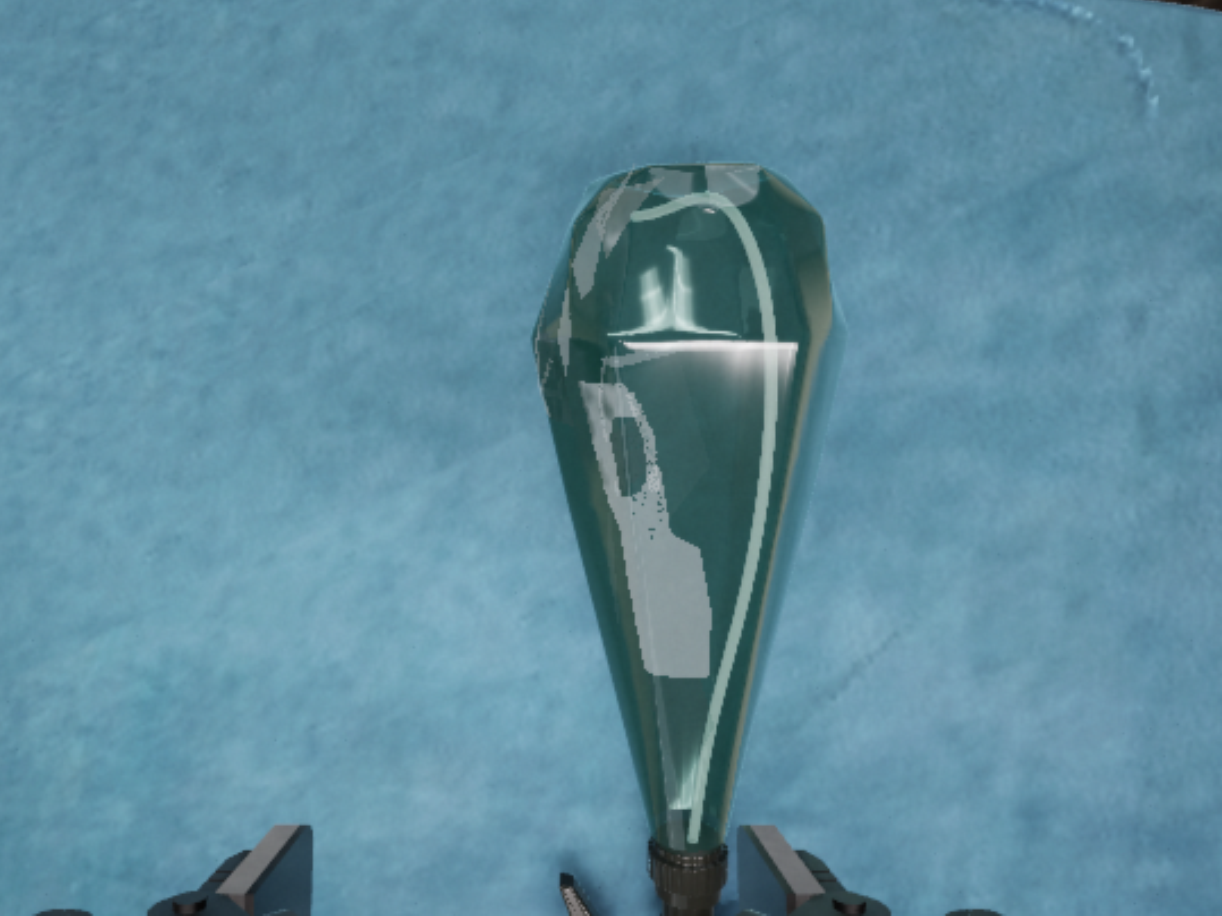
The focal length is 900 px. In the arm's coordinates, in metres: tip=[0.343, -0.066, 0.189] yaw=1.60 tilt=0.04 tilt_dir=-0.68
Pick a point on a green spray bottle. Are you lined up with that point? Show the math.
Green spray bottle: at (692, 359)
Going straight down, the gripper lands at: (546, 685)
Gap right in the picture ~ 0.045 m
Gap up in the picture ~ 0.116 m
Picture right, in the arm's axes = (cos(yaw), sin(yaw)) = (cos(1.60), sin(1.60)) = (-0.029, 1.000)
Picture up, in the arm's axes = (-sin(yaw), cos(yaw)) = (-1.000, -0.029)
Move = gap right * picture right + gap up * picture up = 0.045 * (-0.029, 1.000) + 0.116 * (-1.000, -0.029) = (-0.117, 0.042) m
Target = tip + move = (0.343, -0.066) + (-0.117, 0.042) = (0.226, -0.024) m
Length of the move = sqrt((-0.117)**2 + 0.042**2) = 0.124 m
Lined up (within 0.02 m)? 0.124 >= 0.02, so no
